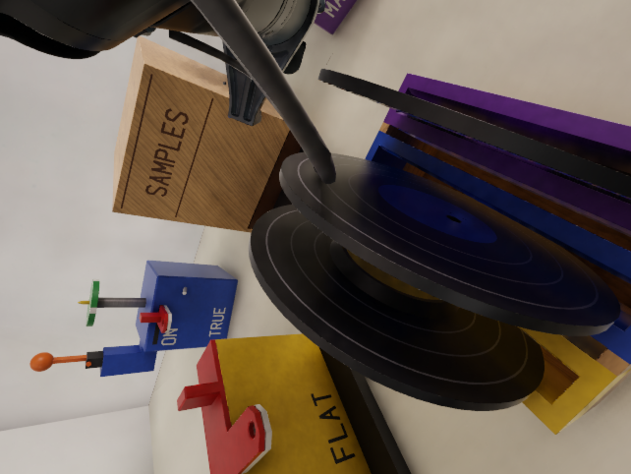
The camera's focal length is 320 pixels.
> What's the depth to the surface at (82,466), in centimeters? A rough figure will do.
71
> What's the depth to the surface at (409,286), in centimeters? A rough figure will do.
14
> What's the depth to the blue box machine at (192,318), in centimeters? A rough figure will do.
48
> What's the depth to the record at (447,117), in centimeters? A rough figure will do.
8
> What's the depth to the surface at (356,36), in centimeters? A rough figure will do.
35
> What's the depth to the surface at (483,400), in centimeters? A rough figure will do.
10
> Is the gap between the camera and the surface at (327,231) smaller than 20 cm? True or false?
True
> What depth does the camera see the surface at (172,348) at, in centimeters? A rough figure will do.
47
